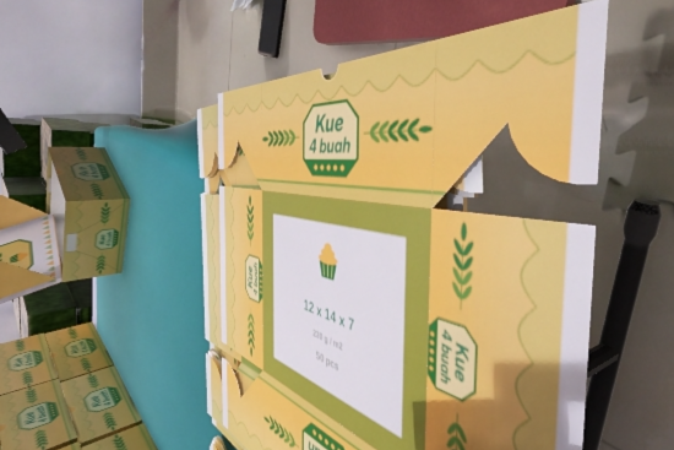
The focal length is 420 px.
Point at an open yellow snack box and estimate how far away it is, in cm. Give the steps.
Location: (31, 242)
Endpoints: (64, 147), (64, 282)
Size in the image = 282 - 147 = 135 px
Physical size ≈ 18.5 cm
Depth = focal length · physical size / size in the image = 420 · 18.5 / 135 = 57.6 cm
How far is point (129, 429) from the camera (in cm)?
53.2
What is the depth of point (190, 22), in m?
1.25
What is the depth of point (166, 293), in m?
0.46
